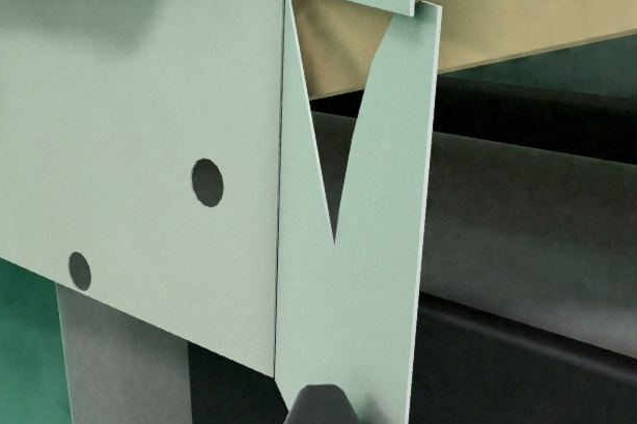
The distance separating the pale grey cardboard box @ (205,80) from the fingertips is 7.5 centimeters.
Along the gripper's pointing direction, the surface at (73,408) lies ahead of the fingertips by 26.2 centimeters.
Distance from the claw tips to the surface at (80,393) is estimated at 37.2 centimeters.
